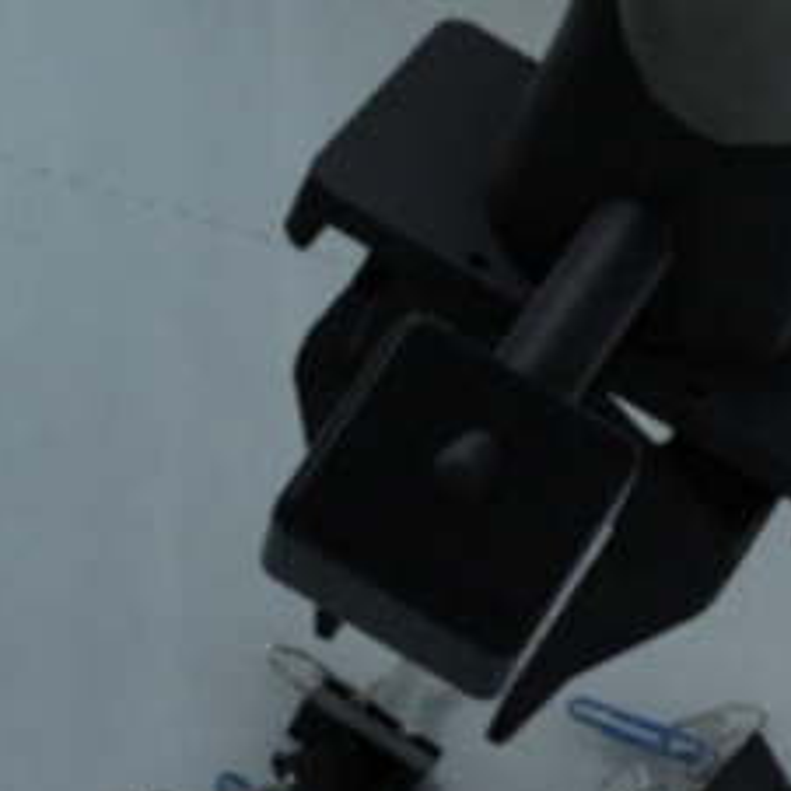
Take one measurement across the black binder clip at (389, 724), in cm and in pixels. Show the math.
Actual span ~ 2.5 cm
Opposite edges: (324, 682), (440, 757)
Apparent span = sqrt((440 - 324)**2 + (757 - 682)**2) = 138 px
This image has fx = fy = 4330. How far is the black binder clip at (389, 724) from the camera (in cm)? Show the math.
Depth = focal length * actual span / apparent span = 4330 * 2.5 / 138 = 78.4 cm
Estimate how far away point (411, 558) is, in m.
0.622
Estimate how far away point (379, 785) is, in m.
0.774
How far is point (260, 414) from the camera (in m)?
0.842
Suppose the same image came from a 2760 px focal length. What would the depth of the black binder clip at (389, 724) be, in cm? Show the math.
Depth = focal length * actual span / apparent span = 2760 * 2.5 / 138 = 50.0 cm
